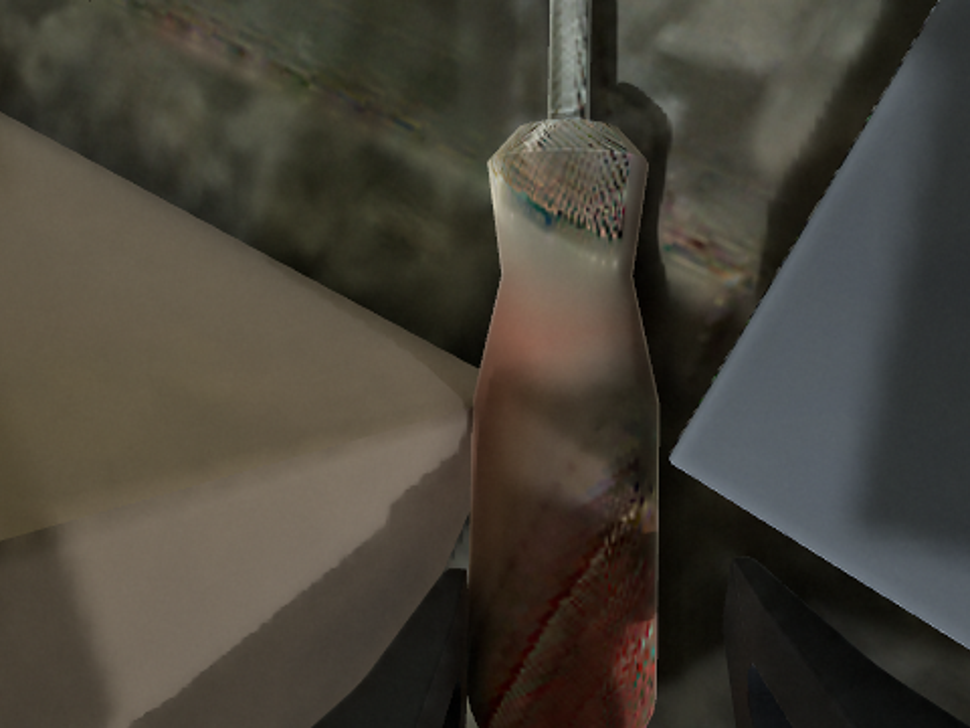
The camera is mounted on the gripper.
Does the point at (49,168) appear on the left or right relative to the tool tip?

left

How far forward is the point at (229,274), measured from the fingertips along where the gripper points? (Unit: meters) Number only.

0.023

For a straight-on approach to the point at (619,164), what lateral and vertical repositioning does the gripper need first? (Unit: meters) Number only. Positive means left and up.

[-0.002, 0.060]

Along the gripper's pointing direction, how far is the fingertip plane from the point at (619,164)? (Unit: meters) Number only.

0.015

